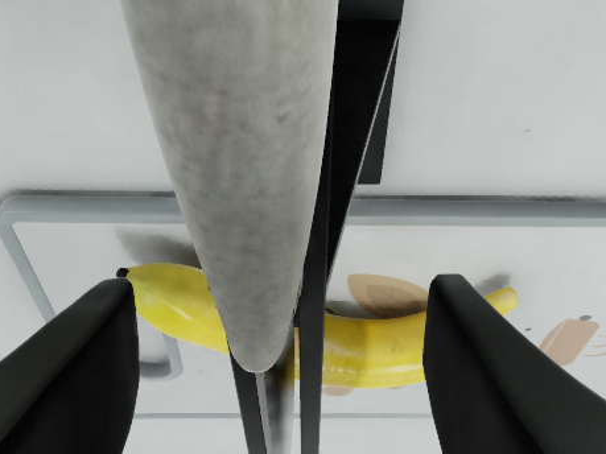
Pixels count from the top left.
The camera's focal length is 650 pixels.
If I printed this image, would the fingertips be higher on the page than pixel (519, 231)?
No.
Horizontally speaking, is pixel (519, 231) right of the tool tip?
Yes
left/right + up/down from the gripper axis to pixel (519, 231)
The in-plane displacement from the gripper axis to pixel (519, 231) amounts to 10.0 centimeters to the right and 6.5 centimeters down.
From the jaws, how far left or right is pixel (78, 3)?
For the fingers to line up with pixel (78, 3), the hand should shift 7.1 centimeters to the left.
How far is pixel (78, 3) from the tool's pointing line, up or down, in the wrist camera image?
In end-effector coordinates, the vertical delta from the gripper's pointing axis to pixel (78, 3) is 4.2 centimeters up.
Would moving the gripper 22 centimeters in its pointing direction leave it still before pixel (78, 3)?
No
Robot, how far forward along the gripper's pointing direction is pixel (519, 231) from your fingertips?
The gripper's remaining advance to be level with pixel (519, 231) is 15.2 centimeters.
